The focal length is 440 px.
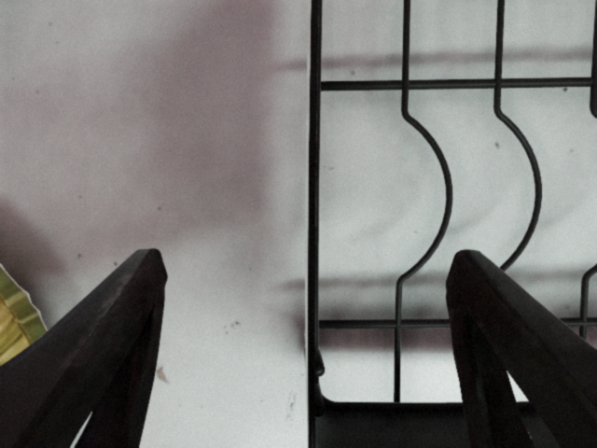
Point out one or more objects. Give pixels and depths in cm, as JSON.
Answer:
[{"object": "black dish rack", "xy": [381, 428], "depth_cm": 15.4}]

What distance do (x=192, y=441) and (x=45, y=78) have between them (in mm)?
167

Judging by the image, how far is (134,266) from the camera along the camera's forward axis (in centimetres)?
8.9

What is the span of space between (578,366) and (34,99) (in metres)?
0.204

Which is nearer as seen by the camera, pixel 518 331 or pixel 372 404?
pixel 518 331

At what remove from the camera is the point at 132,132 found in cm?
18.4

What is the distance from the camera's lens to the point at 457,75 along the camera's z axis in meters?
0.183

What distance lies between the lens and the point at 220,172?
18.5 centimetres

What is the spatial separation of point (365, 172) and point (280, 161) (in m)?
0.036

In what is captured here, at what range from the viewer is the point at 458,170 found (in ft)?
0.612

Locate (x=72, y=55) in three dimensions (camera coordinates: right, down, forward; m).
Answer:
(-0.093, -0.069, 0.181)

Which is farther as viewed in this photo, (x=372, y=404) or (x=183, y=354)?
(x=183, y=354)

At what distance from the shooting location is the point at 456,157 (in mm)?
186

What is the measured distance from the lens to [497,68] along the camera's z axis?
0.158 metres

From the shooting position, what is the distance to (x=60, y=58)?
18.1cm

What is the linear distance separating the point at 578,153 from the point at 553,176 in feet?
0.047

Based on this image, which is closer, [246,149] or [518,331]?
[518,331]

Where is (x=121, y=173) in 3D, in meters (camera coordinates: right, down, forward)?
(-0.074, -0.021, 0.185)
